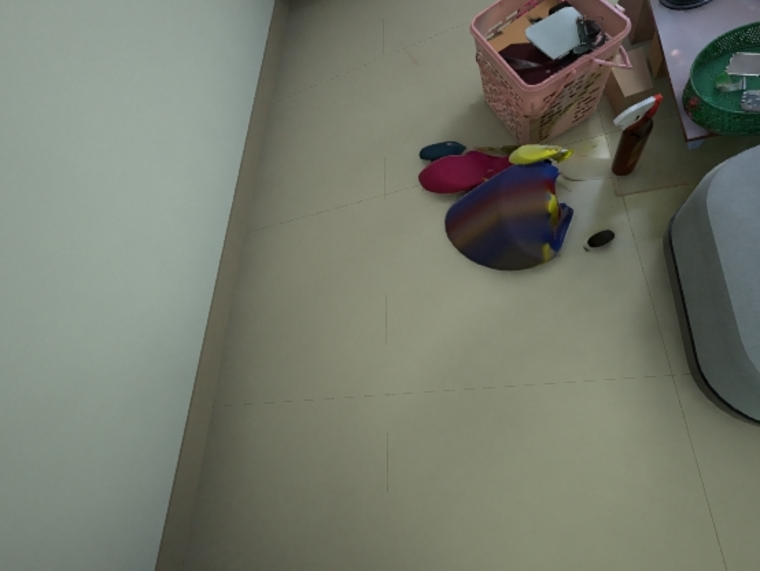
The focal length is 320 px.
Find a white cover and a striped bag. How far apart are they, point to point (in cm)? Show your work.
White cover: pixel (550, 29), depth ~ 93.4 cm
Striped bag: pixel (526, 236), depth ~ 97.0 cm
Offset in the image plane ~ 59.9 cm
Depth offset = 97.0 - 93.4 = 3.6 cm
Straight-line distance = sqrt(offset in the image plane**2 + depth offset**2) = sqrt(59.9**2 + 3.6**2) = 60.0 cm
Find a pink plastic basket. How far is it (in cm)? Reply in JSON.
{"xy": [532, 114], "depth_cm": 99.6}
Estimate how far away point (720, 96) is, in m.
0.791
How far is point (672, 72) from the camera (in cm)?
85.4
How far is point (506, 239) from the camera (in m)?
0.984
